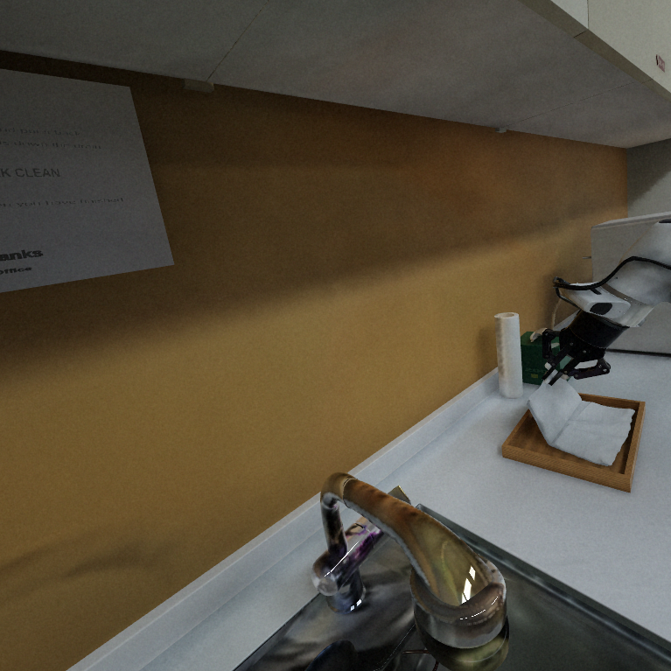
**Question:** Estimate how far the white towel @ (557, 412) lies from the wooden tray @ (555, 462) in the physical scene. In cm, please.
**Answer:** 14.1 centimetres

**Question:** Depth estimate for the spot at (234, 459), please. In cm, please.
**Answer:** 51.0 centimetres

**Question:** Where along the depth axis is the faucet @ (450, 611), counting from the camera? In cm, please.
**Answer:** 21.4 centimetres

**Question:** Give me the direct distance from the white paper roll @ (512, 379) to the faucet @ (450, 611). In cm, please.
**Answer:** 78.4 centimetres

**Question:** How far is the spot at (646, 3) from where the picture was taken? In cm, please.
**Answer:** 62.6 centimetres

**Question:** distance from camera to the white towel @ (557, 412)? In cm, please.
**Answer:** 73.1 centimetres

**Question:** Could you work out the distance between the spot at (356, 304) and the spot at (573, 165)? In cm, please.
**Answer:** 122.4 centimetres

